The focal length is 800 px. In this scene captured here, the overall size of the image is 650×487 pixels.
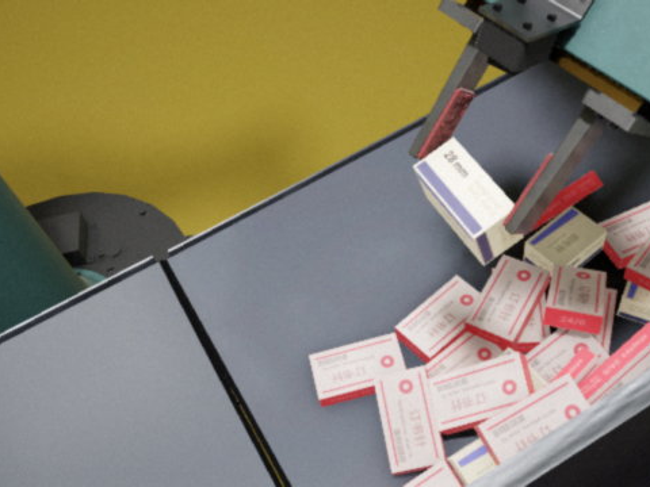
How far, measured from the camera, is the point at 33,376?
65.0 centimetres

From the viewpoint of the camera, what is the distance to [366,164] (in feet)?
2.42

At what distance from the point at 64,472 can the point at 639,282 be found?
450 mm

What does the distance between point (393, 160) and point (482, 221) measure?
14.21 inches

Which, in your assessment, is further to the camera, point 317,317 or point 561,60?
point 317,317

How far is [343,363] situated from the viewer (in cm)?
60.0

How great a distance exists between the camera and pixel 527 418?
50.0 cm

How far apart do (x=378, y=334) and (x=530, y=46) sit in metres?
0.34

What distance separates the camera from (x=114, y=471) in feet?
1.94

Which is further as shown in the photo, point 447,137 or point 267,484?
point 267,484

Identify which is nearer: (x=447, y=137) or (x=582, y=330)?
(x=447, y=137)

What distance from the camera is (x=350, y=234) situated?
0.69m

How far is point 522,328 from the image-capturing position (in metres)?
0.58

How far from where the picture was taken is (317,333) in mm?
637

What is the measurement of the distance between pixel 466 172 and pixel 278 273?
1.017 feet

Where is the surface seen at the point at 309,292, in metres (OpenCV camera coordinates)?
(-0.013, 0.041, 0.661)

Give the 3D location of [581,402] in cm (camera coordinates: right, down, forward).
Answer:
(16.1, 10.0, 50.2)

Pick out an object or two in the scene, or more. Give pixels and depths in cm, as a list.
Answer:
- red-white box (511,282): 60.4 cm
- cream box (458,192): 39.0 cm
